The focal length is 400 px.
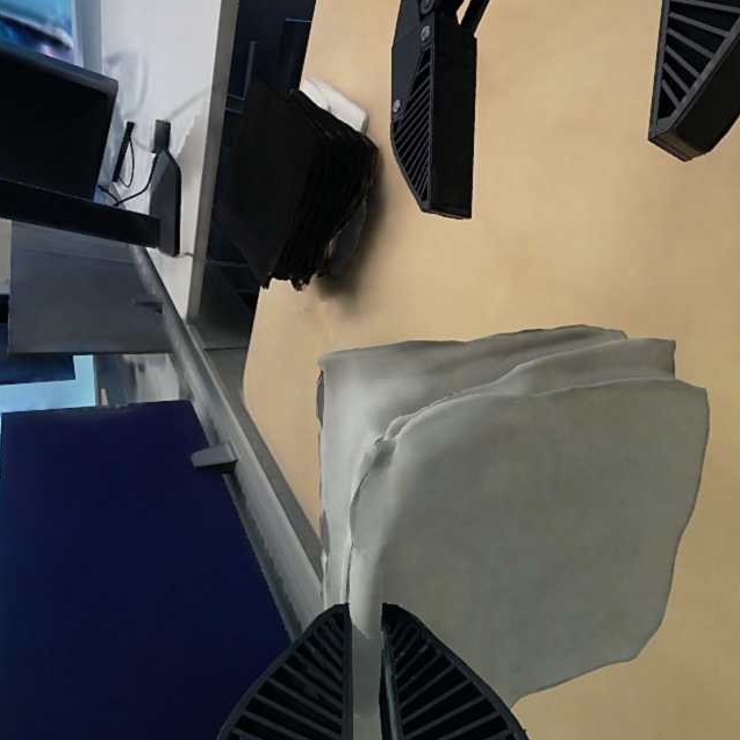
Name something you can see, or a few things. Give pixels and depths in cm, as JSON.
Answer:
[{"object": "folded black towel", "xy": [309, 212], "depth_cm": 43.2}]

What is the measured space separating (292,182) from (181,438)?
0.522 meters

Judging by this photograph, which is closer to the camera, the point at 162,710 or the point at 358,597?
the point at 358,597

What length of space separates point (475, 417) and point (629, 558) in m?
0.112

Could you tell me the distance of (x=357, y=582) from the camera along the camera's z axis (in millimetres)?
100

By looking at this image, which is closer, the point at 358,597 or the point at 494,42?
the point at 358,597

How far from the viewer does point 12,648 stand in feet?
1.309

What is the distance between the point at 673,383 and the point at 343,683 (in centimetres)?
16.1

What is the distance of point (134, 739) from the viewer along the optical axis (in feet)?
1.239

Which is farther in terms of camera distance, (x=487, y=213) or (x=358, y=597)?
(x=487, y=213)

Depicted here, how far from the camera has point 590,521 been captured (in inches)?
6.22

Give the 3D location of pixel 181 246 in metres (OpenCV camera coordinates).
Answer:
(-0.433, -0.278, 0.913)

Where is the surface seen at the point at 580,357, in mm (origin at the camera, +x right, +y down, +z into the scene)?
(79, -4, 156)

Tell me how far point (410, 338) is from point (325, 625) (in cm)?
35.6

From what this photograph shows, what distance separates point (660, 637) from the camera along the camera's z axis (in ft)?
0.878

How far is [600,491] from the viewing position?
15.8 centimetres

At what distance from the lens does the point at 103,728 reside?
37.6 cm

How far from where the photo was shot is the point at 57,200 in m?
0.868
